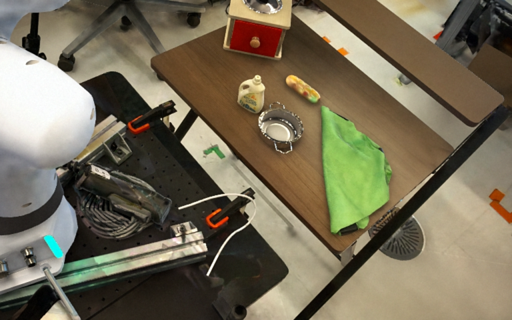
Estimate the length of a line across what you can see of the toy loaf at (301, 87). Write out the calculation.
True size ≈ 9.9 cm
Opposite edges: (287, 77), (319, 101)
Size in the image = √((319 - 287)² + (101 - 77)²) = 40 px
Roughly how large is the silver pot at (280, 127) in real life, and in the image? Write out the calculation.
True size ≈ 9.9 cm
Opposite edges: (261, 113), (296, 140)
Size in the image = √((296 - 261)² + (140 - 113)²) = 44 px
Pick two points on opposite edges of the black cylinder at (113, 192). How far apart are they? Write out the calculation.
True size ≈ 11.7 cm
Opposite edges: (94, 225), (125, 173)
Size in the image = √((125 - 94)² + (225 - 173)²) = 61 px
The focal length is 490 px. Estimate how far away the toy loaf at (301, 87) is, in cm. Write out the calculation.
Distance from the camera = focal length · true size / size in the image = 490 · 9.9 / 40 = 121.3 cm
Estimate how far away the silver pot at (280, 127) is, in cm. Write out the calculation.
Distance from the camera = focal length · true size / size in the image = 490 · 9.9 / 44 = 110.2 cm
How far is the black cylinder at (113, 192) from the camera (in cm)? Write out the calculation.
Distance from the camera = focal length · true size / size in the image = 490 · 11.7 / 61 = 94.0 cm
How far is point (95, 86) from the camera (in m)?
1.08
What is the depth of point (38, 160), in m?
0.49
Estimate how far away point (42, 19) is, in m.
2.16
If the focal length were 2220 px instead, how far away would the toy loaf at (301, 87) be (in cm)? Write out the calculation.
Distance from the camera = focal length · true size / size in the image = 2220 · 9.9 / 40 = 549.5 cm
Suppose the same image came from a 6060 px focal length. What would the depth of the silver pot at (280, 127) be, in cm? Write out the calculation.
Distance from the camera = focal length · true size / size in the image = 6060 · 9.9 / 44 = 1363.5 cm
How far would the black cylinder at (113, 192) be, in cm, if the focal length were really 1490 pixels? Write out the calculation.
Distance from the camera = focal length · true size / size in the image = 1490 · 11.7 / 61 = 285.8 cm
